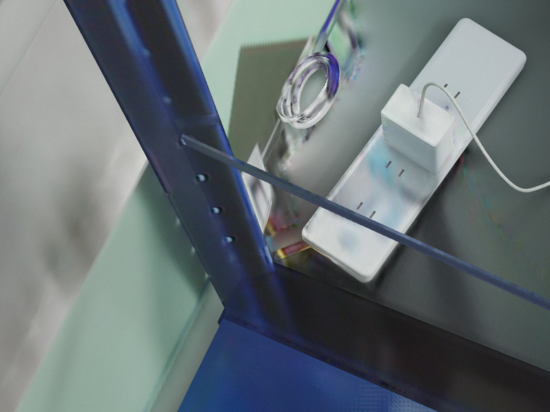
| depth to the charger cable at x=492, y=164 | 96.6 centimeters. |
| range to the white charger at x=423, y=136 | 100.4 centimeters. |
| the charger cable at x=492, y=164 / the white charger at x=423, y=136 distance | 6.5 centimeters. |
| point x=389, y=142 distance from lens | 105.6 centimeters. |
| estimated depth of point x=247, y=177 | 106.3 centimeters. |
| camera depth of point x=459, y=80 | 107.6 centimeters. |
